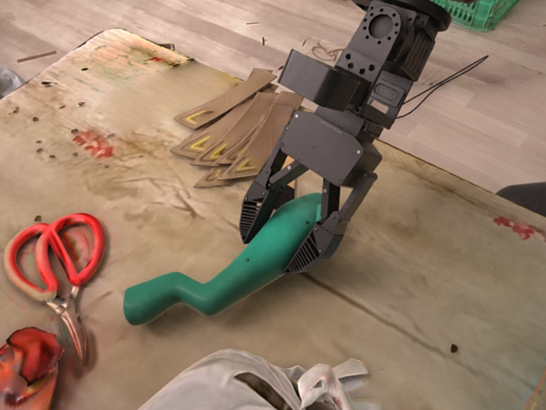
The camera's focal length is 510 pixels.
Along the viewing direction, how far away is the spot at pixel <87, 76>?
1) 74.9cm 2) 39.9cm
1
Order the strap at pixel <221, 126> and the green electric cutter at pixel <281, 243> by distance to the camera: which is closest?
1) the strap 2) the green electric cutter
2
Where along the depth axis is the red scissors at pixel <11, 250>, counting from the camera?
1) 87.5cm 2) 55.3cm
2
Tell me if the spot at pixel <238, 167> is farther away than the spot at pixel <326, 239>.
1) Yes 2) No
1
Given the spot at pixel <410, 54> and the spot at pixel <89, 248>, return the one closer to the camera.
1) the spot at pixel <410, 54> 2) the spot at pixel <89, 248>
1
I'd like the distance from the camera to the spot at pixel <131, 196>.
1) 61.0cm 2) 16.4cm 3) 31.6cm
1
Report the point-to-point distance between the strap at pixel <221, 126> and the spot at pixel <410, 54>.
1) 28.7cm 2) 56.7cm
1
